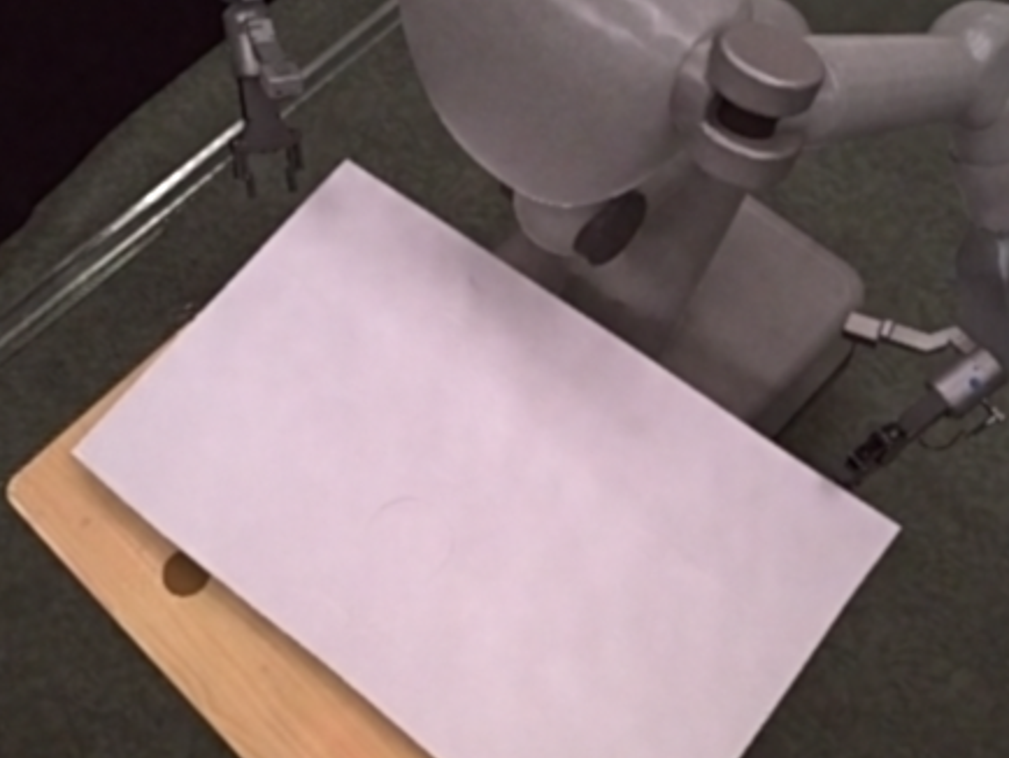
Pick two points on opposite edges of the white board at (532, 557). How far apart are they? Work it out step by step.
Real span ≈ 79.0 cm
Edge pixels: (194, 321), (765, 720)
Apparent span = √((765 - 194)² + (720 - 321)²) = 697 px
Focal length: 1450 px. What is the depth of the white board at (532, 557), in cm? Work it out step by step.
Distance = focal length × real span / apparent span = 1450 × 79.0 / 697 = 164.3 cm
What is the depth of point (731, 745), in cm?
147.4
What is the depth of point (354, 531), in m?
1.605
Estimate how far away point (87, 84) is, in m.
2.499
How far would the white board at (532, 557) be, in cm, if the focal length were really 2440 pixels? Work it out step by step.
Distance = focal length × real span / apparent span = 2440 × 79.0 / 697 = 276.6 cm
